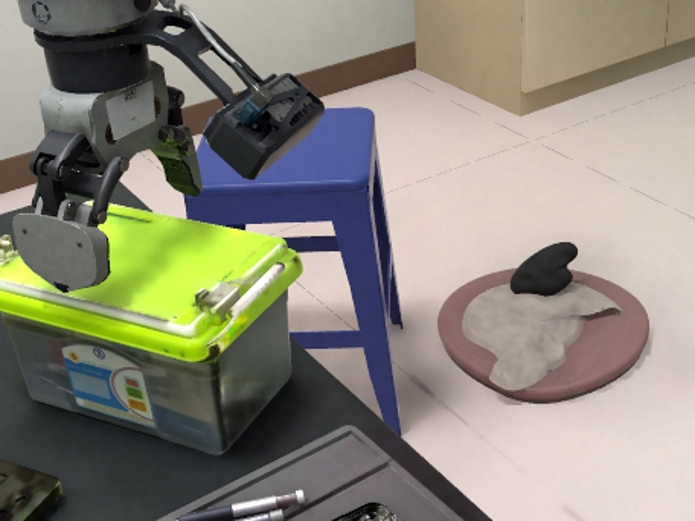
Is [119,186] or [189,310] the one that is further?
[119,186]

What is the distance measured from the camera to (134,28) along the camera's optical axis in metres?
0.600

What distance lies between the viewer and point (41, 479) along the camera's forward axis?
25.74 inches

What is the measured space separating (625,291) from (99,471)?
1493 millimetres

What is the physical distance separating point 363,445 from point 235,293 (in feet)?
0.420

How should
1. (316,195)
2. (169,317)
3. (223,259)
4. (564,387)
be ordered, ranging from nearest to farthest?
1. (169,317)
2. (223,259)
3. (316,195)
4. (564,387)

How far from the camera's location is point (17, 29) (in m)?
2.486

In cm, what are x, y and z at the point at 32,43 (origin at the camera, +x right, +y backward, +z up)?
(-72.5, -251.8, 50.0)

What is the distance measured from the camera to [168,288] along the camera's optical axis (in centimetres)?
65.5

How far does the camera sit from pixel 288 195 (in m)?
1.563

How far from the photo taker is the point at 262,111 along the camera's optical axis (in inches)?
22.62

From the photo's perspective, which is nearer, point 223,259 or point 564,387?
point 223,259

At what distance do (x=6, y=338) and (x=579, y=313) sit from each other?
130.5 cm

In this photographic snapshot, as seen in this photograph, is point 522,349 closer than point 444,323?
Yes

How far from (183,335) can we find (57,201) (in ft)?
0.337

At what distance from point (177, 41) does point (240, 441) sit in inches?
10.05

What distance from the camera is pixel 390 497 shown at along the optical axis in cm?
63.6

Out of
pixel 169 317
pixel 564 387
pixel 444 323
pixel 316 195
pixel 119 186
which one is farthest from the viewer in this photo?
pixel 444 323

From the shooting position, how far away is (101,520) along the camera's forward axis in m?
0.641

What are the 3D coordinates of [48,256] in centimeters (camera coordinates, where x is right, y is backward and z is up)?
(-17.2, -62.8, 0.2)

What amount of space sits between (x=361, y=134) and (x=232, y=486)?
3.554 feet

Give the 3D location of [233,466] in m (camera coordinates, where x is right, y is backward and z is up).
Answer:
(-0.070, -0.673, -0.127)

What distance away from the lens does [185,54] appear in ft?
1.936
